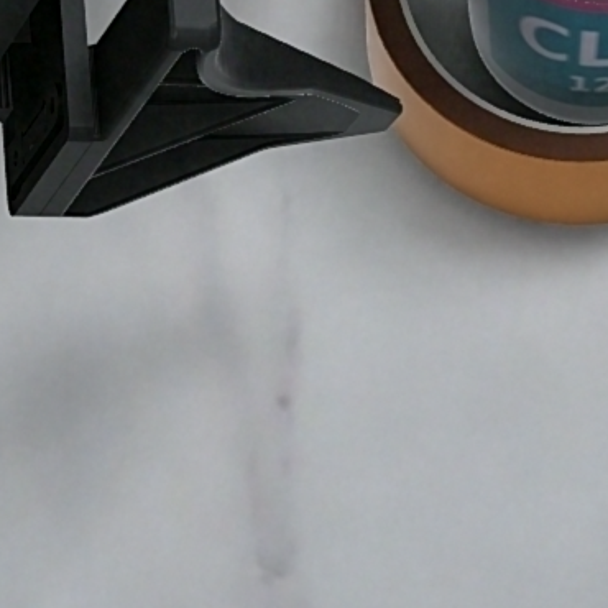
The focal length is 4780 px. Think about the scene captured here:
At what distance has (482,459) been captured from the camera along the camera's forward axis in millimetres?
1061

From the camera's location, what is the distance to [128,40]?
3.038 ft

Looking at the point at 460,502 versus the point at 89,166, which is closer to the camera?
the point at 89,166

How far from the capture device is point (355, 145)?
1.087 metres

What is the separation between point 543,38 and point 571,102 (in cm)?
3.6

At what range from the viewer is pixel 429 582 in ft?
3.451

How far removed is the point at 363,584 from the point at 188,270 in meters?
0.084

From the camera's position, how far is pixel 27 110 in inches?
38.65

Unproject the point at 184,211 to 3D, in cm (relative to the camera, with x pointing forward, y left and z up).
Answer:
(108.3, 2.7, 2.1)

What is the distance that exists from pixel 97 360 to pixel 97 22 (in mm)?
85

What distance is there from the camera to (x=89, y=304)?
1078 mm

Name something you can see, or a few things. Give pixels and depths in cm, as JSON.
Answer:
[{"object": "orange tape roll", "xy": [449, 137], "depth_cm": 105.3}]

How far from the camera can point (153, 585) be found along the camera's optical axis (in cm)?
105.3

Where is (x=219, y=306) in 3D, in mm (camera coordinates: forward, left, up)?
(1075, 19, -1)

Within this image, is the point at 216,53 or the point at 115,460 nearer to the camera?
the point at 216,53

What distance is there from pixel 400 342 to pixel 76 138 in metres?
0.149

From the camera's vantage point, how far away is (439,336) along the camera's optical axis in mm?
1071
